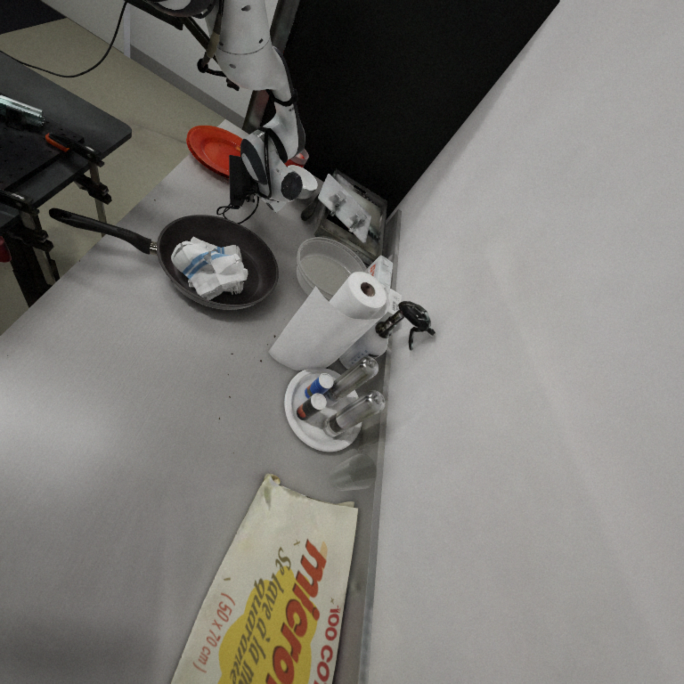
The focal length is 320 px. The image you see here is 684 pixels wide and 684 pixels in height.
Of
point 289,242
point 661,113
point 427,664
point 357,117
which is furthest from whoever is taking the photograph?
point 357,117

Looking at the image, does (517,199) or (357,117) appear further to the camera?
(357,117)

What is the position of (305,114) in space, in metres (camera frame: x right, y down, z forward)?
(-0.147, -0.902, 1.263)

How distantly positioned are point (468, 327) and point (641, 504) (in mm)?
415

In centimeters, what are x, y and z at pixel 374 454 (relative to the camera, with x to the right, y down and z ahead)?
(7.9, 27.3, 77.2)

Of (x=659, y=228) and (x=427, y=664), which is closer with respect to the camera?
(x=659, y=228)

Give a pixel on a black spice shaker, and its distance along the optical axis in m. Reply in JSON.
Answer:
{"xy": [303, 412], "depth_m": 0.783}

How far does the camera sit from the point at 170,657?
0.505m

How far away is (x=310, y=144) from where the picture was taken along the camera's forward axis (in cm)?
134.7

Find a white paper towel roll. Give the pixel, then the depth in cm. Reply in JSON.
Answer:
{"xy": [329, 331], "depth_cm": 71.9}

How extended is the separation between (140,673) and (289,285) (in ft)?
2.877

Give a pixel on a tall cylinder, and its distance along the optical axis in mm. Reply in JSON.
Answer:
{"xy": [362, 376], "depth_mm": 722}

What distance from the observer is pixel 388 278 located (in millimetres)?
1079

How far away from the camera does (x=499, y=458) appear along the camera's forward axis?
19.48 inches

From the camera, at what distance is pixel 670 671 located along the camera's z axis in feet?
0.886

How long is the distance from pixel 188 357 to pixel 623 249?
0.835 metres

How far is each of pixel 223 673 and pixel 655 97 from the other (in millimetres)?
1173

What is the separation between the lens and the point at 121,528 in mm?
549

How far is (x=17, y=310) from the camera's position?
4.619ft

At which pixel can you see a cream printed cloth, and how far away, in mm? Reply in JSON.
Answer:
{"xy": [280, 606], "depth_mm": 602}

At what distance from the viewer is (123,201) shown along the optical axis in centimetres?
193.7
